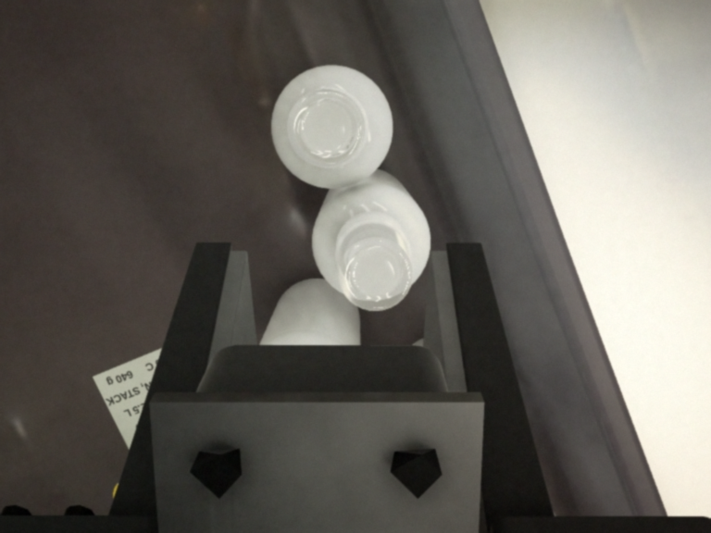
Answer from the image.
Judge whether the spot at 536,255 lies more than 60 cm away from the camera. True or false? false
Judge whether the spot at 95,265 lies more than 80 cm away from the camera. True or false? false
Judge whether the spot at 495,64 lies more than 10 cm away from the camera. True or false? true
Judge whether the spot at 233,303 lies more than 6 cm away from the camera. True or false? true
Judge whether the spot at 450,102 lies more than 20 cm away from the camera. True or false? true
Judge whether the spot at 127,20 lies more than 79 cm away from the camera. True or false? false
